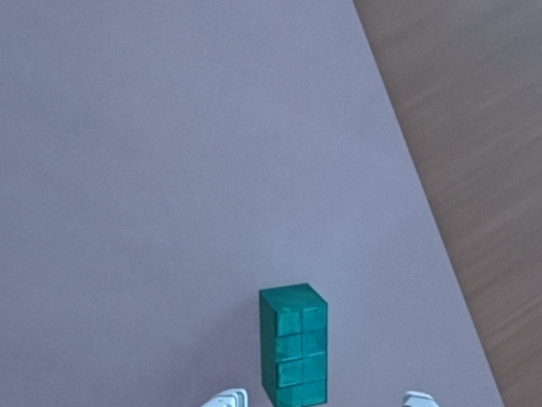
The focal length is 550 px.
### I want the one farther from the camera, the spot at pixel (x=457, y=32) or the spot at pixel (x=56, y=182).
the spot at pixel (x=457, y=32)

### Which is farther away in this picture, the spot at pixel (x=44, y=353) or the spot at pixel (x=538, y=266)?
the spot at pixel (x=538, y=266)

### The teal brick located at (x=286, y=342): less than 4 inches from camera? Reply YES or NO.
NO

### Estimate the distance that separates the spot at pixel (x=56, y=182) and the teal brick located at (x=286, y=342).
3.6 inches

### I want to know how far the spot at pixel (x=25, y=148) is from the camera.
6.7 inches

